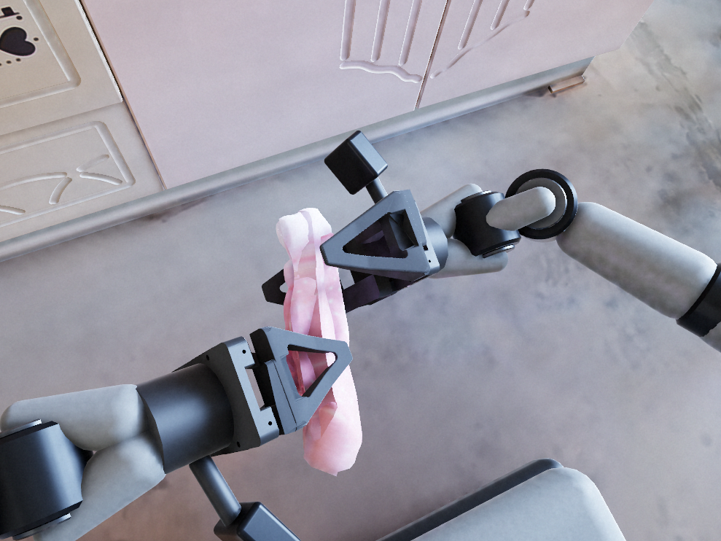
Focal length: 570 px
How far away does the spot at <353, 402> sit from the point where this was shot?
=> 40.9 cm
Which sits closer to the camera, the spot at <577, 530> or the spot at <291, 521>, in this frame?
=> the spot at <577, 530>
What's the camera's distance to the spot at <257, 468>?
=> 78.6 cm
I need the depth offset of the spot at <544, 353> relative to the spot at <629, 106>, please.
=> -20.0 cm
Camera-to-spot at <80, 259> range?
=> 86.7 cm
